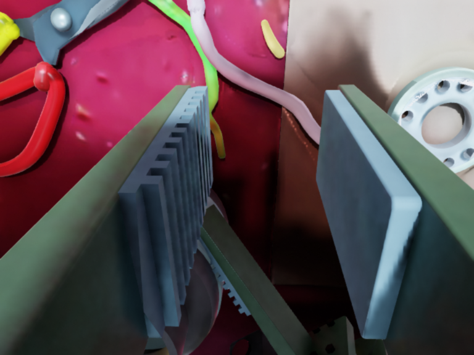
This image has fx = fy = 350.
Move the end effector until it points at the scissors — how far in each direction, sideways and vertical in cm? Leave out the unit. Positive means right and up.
[-9.3, 1.5]
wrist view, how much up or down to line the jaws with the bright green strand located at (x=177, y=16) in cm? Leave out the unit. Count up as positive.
1.9
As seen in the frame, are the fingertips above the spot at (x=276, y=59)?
no
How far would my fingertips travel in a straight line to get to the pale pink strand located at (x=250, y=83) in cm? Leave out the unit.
8.8
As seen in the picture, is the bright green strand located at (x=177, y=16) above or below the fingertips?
above
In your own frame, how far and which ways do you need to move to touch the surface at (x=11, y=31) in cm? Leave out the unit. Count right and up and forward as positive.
[-11.6, 1.2, 9.3]
